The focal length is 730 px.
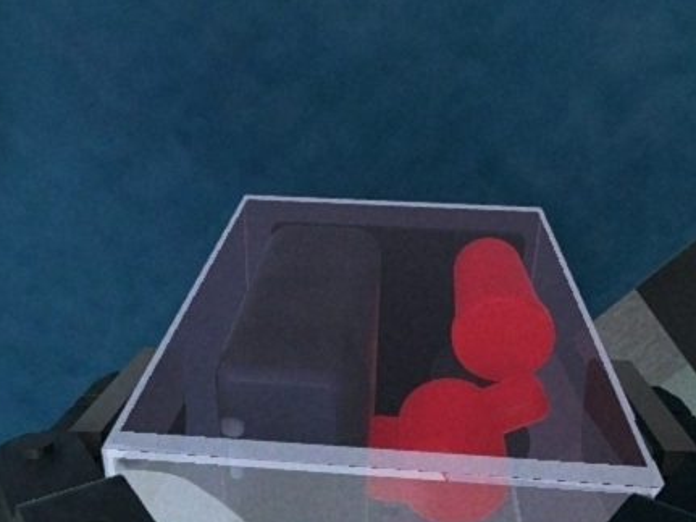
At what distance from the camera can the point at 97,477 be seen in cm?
9.7

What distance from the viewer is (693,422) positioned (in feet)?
0.405

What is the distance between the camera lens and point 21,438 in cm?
10.4

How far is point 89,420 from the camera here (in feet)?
0.376

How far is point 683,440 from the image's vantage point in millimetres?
110

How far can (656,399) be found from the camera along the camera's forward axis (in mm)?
123

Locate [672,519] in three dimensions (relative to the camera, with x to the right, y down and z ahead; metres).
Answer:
(0.035, 0.028, 0.081)

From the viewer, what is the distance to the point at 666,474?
4.25 inches

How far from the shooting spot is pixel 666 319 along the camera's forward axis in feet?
1.573

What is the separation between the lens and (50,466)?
0.100 meters
